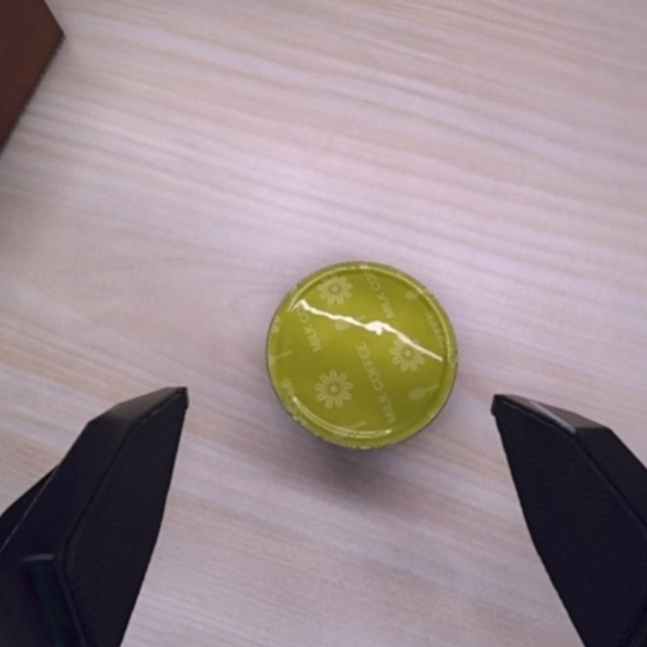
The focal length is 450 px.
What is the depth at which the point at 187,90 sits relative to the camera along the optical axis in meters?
0.19

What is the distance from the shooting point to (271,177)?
0.18 metres

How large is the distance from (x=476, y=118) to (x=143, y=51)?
0.15 meters

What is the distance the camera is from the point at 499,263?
0.17m

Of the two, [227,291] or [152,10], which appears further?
[152,10]

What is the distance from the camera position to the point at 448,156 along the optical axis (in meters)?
0.18

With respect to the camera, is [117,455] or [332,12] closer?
[117,455]

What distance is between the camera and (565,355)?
162 millimetres

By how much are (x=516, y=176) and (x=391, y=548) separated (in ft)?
0.49

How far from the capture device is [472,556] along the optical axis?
143mm

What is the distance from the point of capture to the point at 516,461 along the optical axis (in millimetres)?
96

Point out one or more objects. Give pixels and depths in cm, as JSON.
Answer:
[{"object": "green topped capsule", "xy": [396, 374], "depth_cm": 12.1}]

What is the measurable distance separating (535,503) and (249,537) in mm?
92

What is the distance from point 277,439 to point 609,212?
15.6 centimetres

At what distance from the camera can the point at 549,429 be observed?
83mm

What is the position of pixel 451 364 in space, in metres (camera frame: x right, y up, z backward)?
(0.036, -0.011, -0.125)

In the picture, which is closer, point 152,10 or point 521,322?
point 521,322

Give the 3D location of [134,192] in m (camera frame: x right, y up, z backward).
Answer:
(-0.074, 0.051, -0.177)
